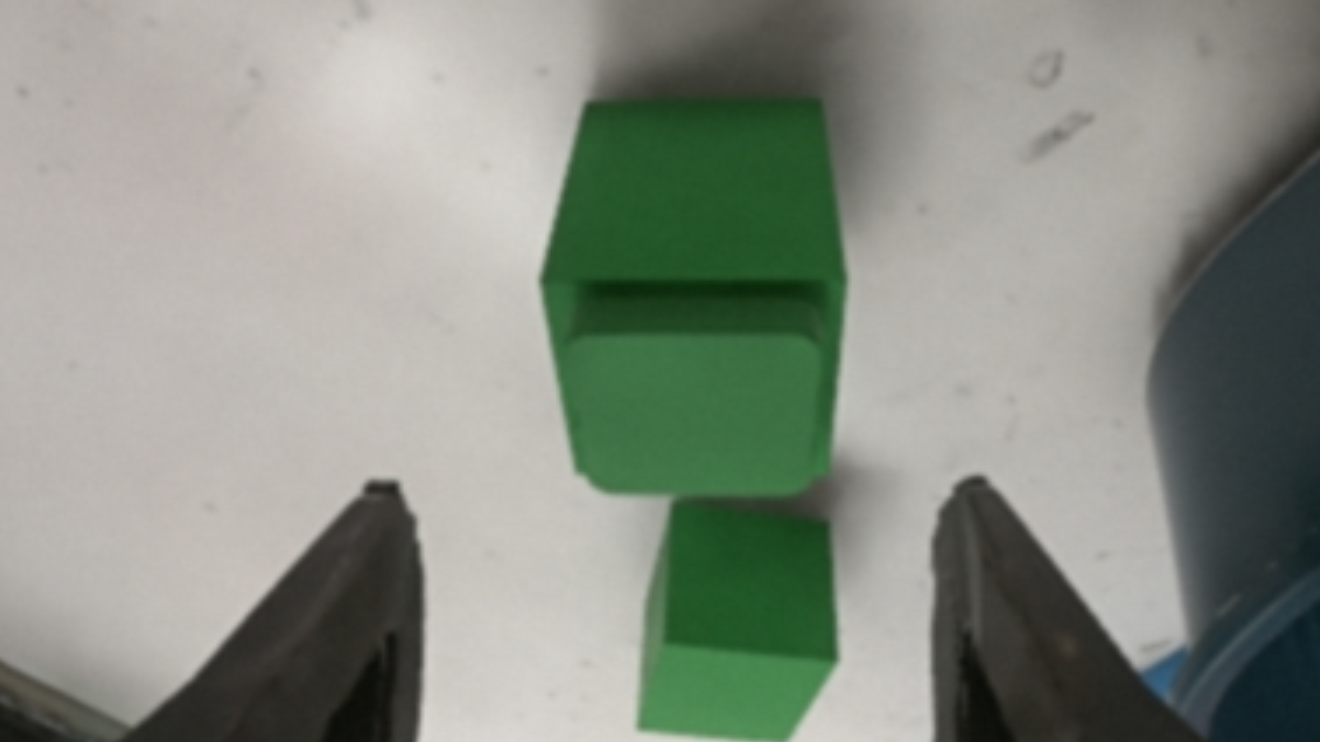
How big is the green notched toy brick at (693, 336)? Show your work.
Actual size ≈ 5.1 cm
Endpoints: (693, 98), (693, 497)
Apparent size = 497 - 98 = 399 px
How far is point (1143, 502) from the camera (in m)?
0.187
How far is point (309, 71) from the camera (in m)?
0.122
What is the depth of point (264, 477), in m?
0.186
